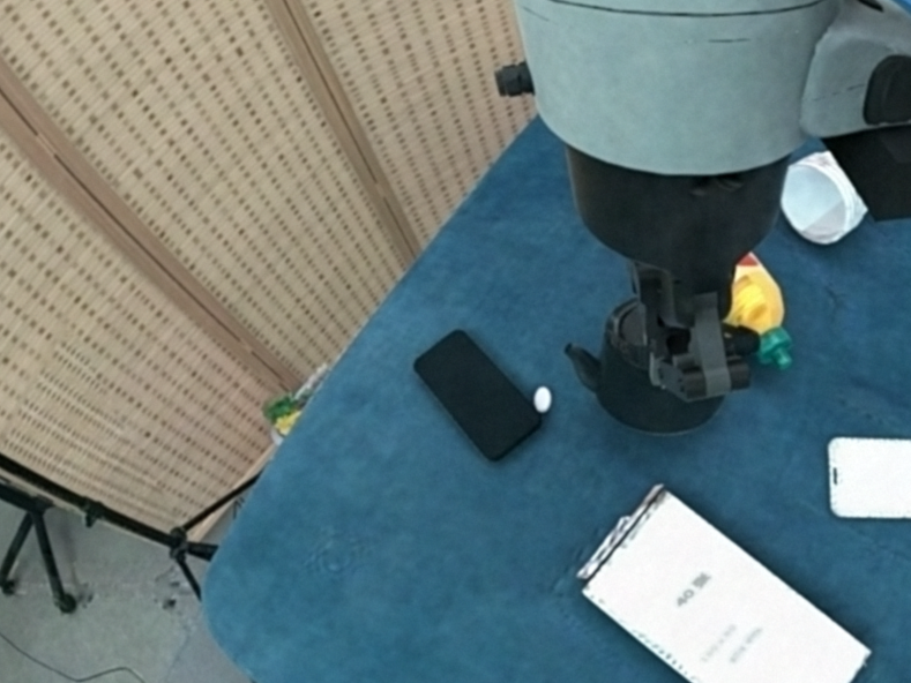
> What does the black phone measure across (metres)? Format: JSON
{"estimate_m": 0.052}
> In three-dimensional space, how far apart are the black tripod seen at (180,552) and the black phone seen at (492,429) (metres)? Format: JSON
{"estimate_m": 0.744}
